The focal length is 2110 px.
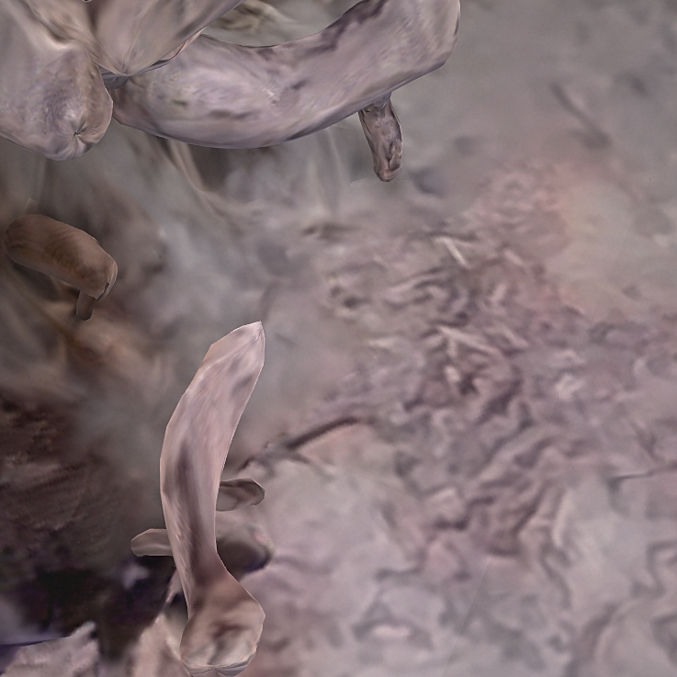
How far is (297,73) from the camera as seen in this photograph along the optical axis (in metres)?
0.909

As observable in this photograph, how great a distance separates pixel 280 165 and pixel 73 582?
22.5 centimetres

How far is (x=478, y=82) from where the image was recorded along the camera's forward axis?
3.413ft

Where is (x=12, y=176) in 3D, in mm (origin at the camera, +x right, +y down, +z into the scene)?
(-138, -68, 888)

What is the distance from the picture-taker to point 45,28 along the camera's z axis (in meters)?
0.689

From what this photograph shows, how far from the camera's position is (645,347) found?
964 mm

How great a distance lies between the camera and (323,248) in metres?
0.970

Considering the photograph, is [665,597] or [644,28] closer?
[665,597]

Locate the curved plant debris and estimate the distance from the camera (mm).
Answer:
(186, 490), 845 mm

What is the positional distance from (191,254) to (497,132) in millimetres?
179

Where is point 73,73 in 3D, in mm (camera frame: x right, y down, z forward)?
(-86, -86, 686)

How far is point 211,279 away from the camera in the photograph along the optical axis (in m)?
0.939

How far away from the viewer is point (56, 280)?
914 mm

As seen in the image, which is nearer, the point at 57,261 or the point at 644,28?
the point at 57,261

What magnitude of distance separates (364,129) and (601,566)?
22.8cm

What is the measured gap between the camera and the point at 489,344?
3.134 feet

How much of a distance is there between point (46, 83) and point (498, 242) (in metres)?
0.352

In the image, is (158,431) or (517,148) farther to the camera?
(517,148)
